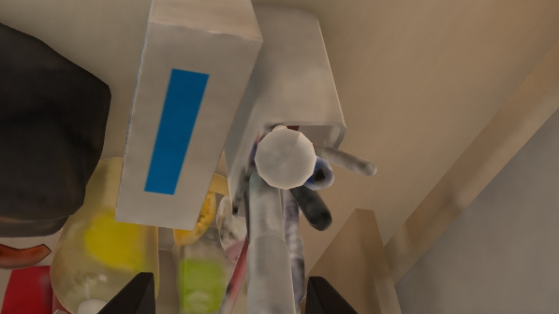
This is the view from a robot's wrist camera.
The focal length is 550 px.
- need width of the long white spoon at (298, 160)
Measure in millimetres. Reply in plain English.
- Around 17 millimeters, I'd say.
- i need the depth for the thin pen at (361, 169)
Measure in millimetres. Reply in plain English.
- Depth: 246 millimeters.
